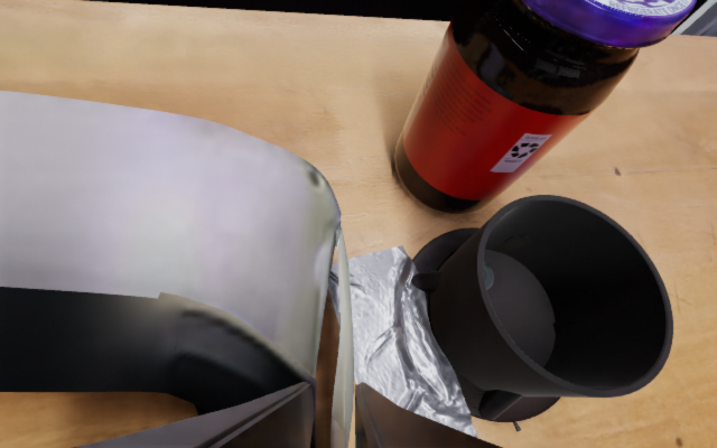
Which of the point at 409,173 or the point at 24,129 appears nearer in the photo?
the point at 24,129

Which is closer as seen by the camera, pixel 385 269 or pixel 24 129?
pixel 24 129

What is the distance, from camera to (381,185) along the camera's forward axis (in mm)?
217

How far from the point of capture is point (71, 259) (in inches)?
3.89

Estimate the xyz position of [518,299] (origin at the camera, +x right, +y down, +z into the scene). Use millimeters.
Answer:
(90, 43, 198)

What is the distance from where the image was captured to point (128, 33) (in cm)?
23.1

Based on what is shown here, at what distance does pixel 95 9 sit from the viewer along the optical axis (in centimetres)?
23.5

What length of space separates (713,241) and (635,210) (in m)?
0.058

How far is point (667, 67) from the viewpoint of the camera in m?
0.317

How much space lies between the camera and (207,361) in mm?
109

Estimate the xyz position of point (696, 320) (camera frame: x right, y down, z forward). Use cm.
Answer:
(20.9, 6.0, 21.6)

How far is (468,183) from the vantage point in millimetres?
177

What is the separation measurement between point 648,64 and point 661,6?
282mm

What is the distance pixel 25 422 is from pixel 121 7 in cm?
25.0

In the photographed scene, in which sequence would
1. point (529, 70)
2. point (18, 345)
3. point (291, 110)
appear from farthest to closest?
point (291, 110)
point (529, 70)
point (18, 345)

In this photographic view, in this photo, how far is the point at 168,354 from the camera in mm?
102

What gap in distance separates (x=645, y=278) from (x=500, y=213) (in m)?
0.067
